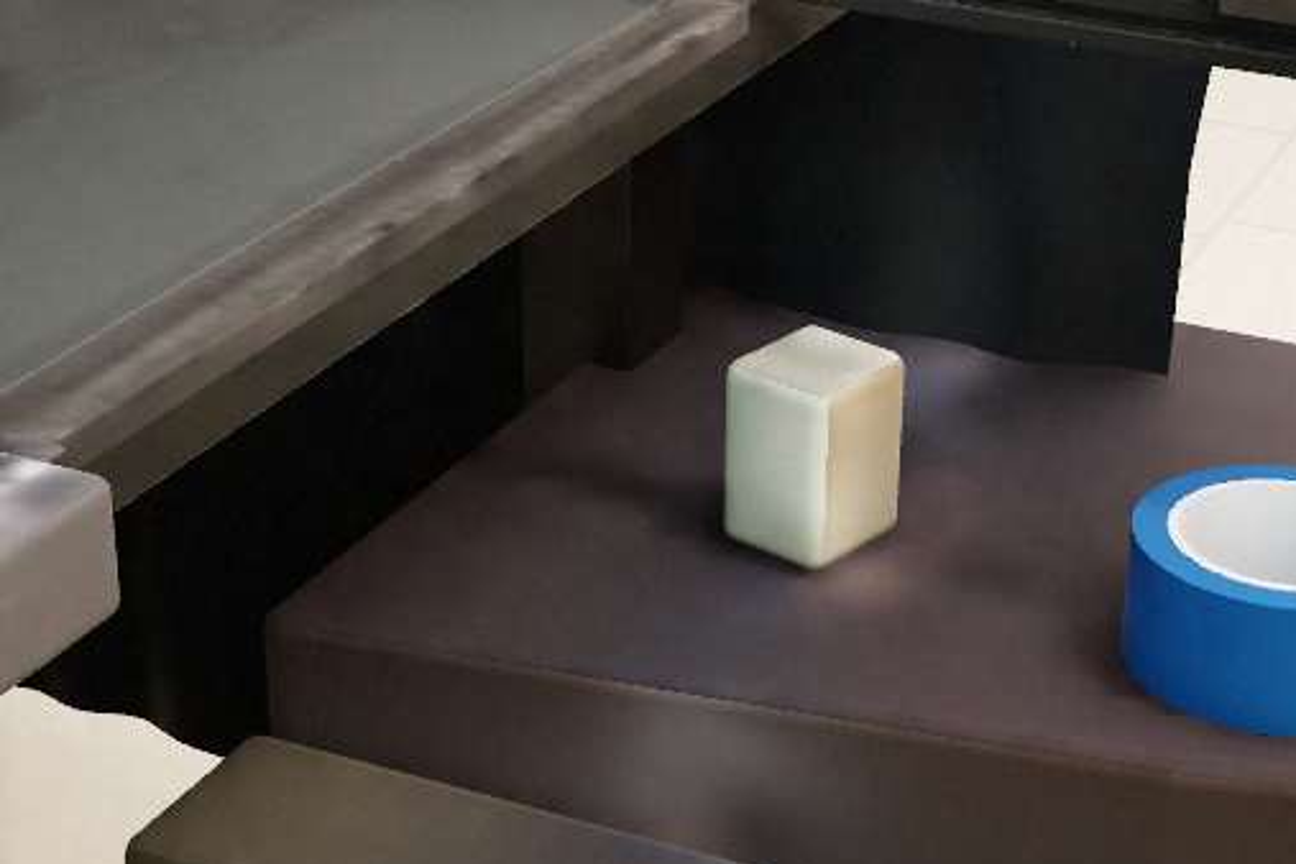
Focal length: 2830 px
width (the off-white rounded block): 6 centimeters
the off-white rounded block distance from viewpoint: 96 centimeters
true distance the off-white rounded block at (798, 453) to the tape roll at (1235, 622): 17 centimeters
